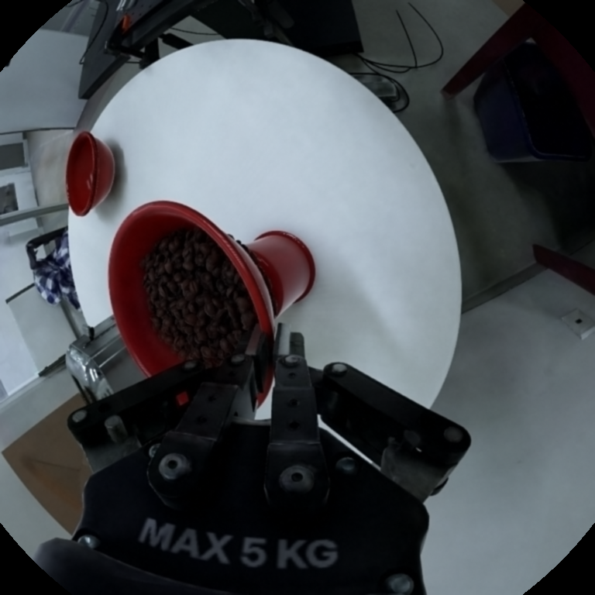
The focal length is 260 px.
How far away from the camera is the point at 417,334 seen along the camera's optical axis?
0.272 metres

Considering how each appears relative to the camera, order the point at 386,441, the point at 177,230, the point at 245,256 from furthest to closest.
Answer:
the point at 177,230 → the point at 245,256 → the point at 386,441

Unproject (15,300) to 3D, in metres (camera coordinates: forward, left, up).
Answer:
(0.749, 1.456, -0.018)

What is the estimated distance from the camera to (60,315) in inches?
37.27

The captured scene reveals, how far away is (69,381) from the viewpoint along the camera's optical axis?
94.7cm

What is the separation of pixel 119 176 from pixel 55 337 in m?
1.165

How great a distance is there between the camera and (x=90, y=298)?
540 mm

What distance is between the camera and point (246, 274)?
120mm

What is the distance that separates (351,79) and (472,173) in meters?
0.830

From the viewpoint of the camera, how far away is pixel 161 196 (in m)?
0.333

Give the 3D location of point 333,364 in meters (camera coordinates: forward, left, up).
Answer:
(0.096, -0.014, -0.026)

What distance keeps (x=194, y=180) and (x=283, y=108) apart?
152 millimetres

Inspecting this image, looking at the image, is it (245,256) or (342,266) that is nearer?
(245,256)

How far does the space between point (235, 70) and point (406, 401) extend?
1.227 feet

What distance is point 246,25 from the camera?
12.42 inches

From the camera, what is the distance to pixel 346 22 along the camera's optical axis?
51.7 cm

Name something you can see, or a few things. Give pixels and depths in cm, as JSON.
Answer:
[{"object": "red bowl", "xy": [128, 287], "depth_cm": 19.2}]

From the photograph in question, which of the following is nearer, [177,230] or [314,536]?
[314,536]
